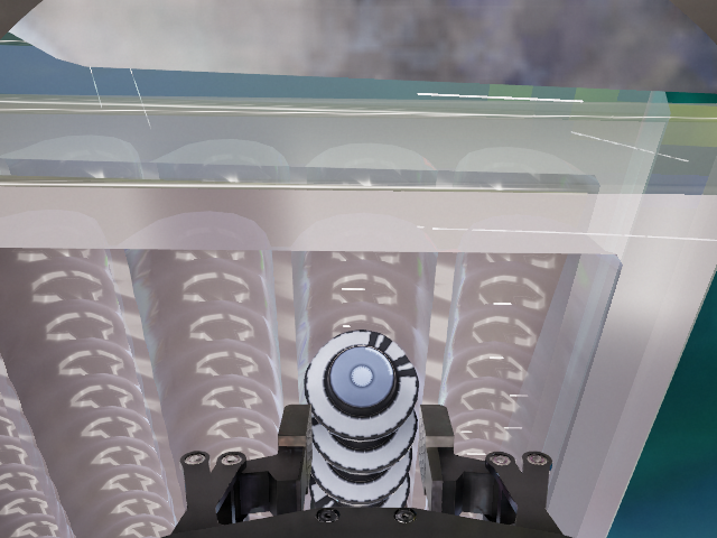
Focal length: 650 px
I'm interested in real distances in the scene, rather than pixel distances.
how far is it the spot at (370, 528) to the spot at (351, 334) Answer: about 110mm
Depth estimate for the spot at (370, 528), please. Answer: about 132mm
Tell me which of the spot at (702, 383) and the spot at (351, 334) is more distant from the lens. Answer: the spot at (702, 383)
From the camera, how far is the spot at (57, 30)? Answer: about 21mm
